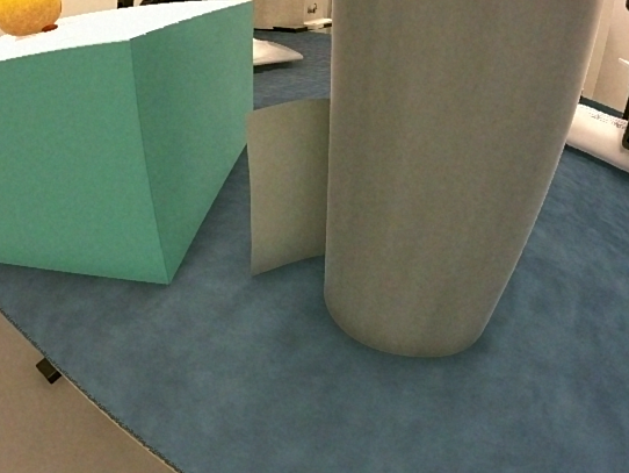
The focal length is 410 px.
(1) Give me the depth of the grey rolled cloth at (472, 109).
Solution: Approximately 0.079 m
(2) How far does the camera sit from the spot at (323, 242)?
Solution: Approximately 0.169 m
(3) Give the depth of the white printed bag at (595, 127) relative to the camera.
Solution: Approximately 0.286 m
